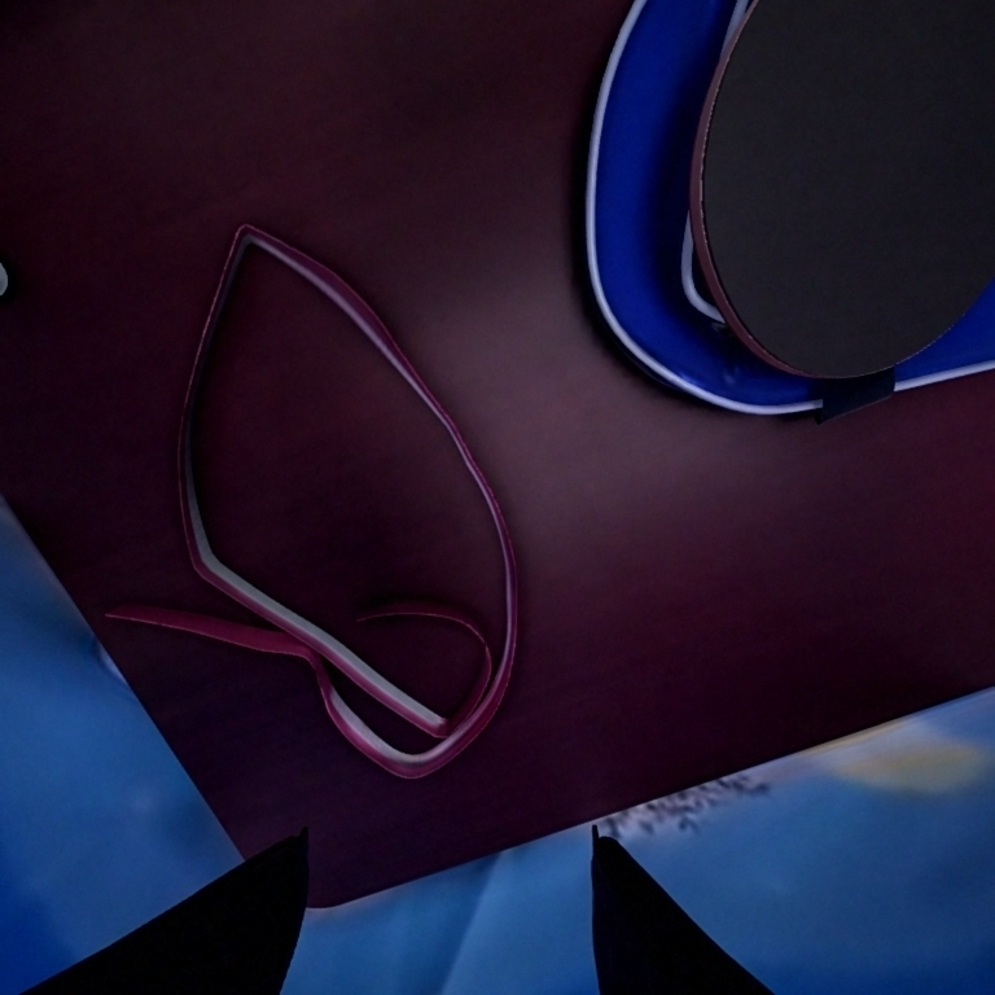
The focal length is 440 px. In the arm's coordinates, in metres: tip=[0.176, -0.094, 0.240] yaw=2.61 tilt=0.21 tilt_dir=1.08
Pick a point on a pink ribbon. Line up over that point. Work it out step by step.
Pink ribbon: at (312, 639)
Where the gripper would land: (478, 549)
Gap right in the image ≈ -0.097 m
Gap up in the image ≈ -0.051 m
Image right, in the arm's axes = (cos(yaw), sin(yaw)) = (cos(2.61), sin(2.61)) = (-0.862, 0.507)
Image up, in the arm's axes = (-sin(yaw), cos(yaw)) = (-0.507, -0.862)
Move = gap right × image right + gap up × image up = -0.097 × (-0.862, 0.507) + (-0.051) × (-0.507, -0.862) = (0.109, -0.005) m
Goal = tip + move = (0.176, -0.094) + (0.109, -0.005) = (0.285, -0.099) m
Length of the move = √(0.109² + (-0.005)²) = 0.109 m
Lined up before the move (within 0.02 m)? 0.109 ≥ 0.02, so no
